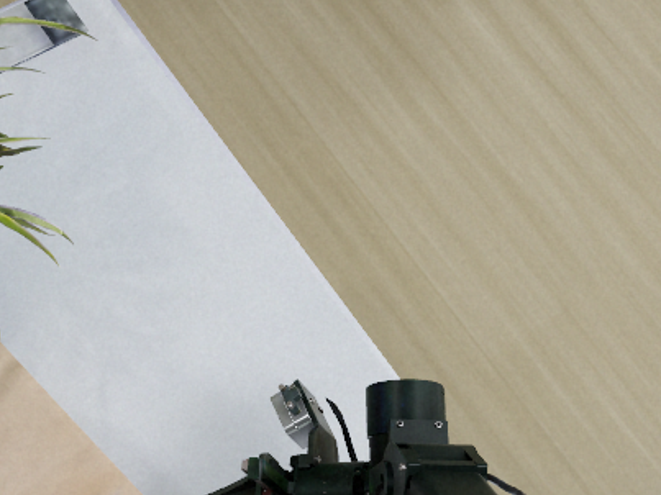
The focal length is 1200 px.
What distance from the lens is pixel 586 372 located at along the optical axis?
213.1cm

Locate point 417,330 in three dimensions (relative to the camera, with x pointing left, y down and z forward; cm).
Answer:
(-15.2, 14.6, 210.2)

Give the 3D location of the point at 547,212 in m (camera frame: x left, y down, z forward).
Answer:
(-0.401, -0.064, 2.258)

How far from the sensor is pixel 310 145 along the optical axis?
2.221 meters

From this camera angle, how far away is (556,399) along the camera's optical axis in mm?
2098

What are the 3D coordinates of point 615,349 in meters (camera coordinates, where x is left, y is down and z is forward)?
(-0.510, 0.185, 2.163)

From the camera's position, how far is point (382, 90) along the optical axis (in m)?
2.302

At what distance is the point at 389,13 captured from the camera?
238.2cm

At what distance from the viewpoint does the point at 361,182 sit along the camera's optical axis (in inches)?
86.92

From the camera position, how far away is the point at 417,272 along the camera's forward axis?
7.056ft

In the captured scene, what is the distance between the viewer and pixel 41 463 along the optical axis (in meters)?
0.922

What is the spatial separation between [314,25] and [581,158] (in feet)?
1.873

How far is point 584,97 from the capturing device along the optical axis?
7.833 feet
